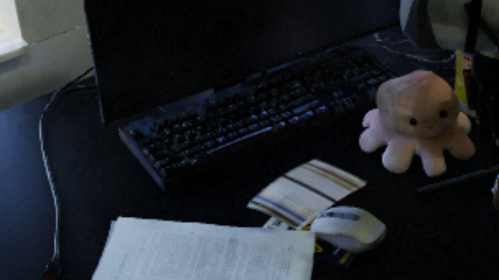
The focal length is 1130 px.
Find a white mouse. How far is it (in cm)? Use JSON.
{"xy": [331, 224], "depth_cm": 148.0}
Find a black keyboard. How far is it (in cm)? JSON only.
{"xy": [321, 94], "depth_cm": 177.0}
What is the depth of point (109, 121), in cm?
163.6
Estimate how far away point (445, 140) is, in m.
1.620
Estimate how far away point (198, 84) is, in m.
1.685
